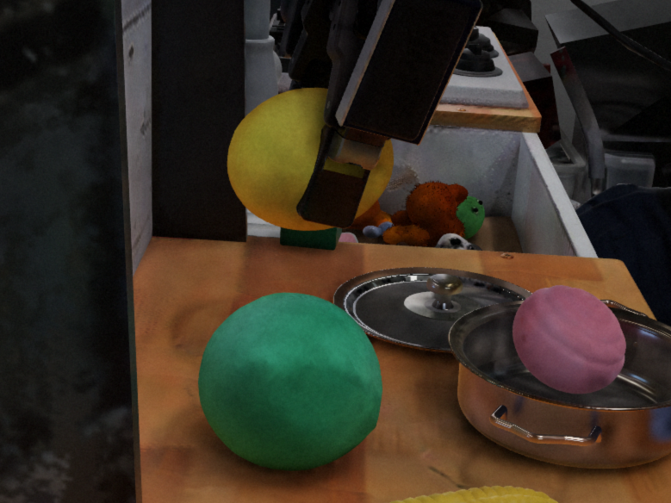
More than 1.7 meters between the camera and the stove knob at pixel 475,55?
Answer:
no
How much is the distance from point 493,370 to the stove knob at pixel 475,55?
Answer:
0.563 meters
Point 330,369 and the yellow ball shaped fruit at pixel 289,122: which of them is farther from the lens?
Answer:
the yellow ball shaped fruit at pixel 289,122
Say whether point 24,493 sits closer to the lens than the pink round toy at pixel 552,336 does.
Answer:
yes
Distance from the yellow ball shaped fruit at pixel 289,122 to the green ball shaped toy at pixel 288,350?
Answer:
0.110 meters
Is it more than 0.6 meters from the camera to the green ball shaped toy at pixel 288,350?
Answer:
no
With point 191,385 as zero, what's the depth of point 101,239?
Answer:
-0.195 meters
